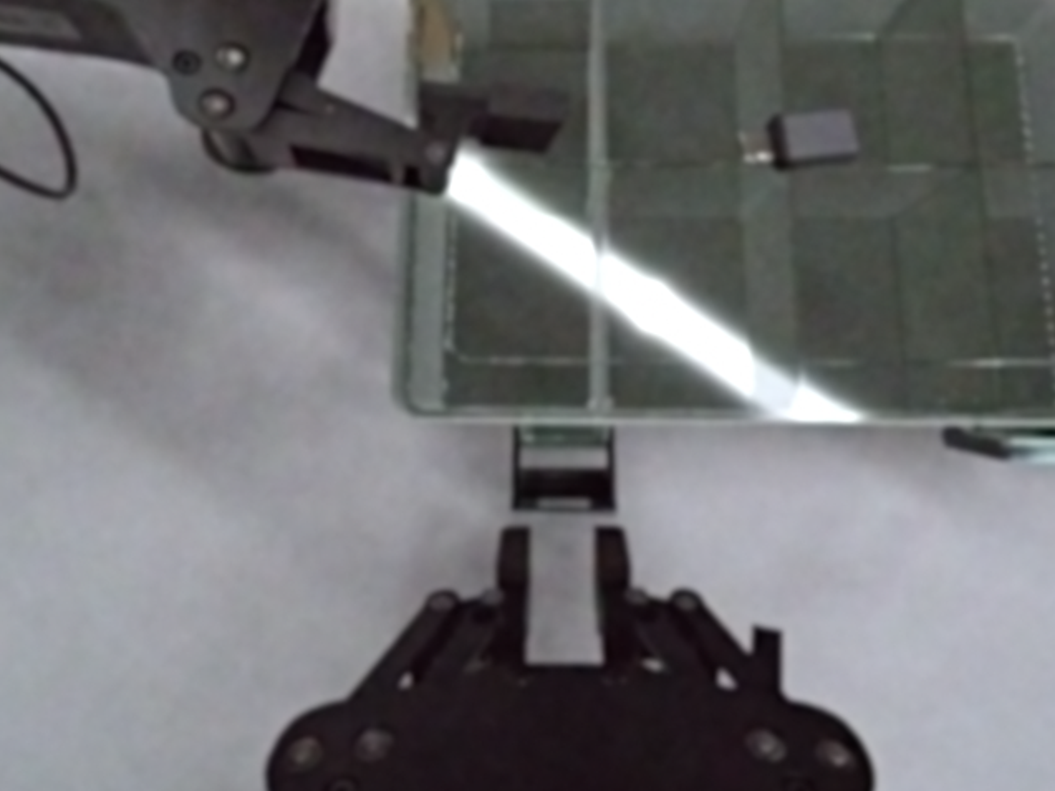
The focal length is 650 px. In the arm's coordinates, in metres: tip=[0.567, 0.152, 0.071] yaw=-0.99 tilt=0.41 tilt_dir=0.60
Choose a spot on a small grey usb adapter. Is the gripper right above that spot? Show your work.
Small grey usb adapter: at (784, 148)
Spot straight below the gripper: (560, 539)
Gap right in the image: about 0.052 m
Gap up in the image: about 0.099 m
Image right, in the arm's axes = (cos(yaw), sin(yaw)) = (cos(-0.99), sin(-0.99)) = (0.549, -0.836)
Image up, in the arm's axes = (-sin(yaw), cos(yaw)) = (0.836, 0.549)
Move = gap right * image right + gap up * image up = 0.052 * (0.549, -0.836) + 0.099 * (0.836, 0.549) = (0.111, 0.011) m
Target = tip + move = (0.567, 0.152) + (0.111, 0.011) = (0.678, 0.163) m
Distance to move = sqrt(0.111^2 + 0.011^2) = 0.112 m
Lined up (within 0.02 m)? 0.112 >= 0.02, so no
